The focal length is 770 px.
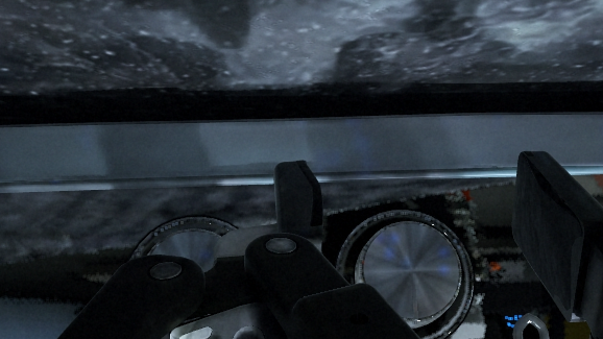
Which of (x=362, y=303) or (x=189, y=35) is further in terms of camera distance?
(x=189, y=35)

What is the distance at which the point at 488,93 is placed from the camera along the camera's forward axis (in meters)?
0.23

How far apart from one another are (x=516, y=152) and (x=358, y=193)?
0.154 ft

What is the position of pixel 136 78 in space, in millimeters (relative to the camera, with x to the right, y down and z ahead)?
(-45, -25, 212)

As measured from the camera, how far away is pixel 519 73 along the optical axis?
0.22 meters

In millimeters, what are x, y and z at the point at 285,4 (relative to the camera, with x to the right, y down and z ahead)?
(-4, -38, 179)

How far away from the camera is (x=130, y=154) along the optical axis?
0.21 meters

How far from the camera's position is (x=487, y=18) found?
0.621 ft

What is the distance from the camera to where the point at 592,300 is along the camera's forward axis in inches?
5.37

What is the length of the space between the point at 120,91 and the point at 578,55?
128mm

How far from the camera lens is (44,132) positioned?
21.2 cm

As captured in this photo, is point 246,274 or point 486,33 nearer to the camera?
point 246,274

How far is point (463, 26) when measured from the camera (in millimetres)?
193

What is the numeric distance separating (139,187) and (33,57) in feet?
0.14

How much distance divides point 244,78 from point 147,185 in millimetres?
40

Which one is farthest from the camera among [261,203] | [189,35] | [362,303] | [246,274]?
[261,203]

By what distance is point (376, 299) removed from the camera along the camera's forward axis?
0.333ft

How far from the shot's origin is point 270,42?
0.20 metres

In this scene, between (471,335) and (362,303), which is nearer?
(362,303)

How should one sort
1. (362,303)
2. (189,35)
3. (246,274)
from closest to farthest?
1. (362,303)
2. (246,274)
3. (189,35)

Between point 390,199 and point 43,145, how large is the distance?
97 millimetres

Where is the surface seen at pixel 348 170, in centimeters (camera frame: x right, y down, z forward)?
(1.3, 0.0, 21.5)

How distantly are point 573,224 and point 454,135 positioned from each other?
3.16 inches
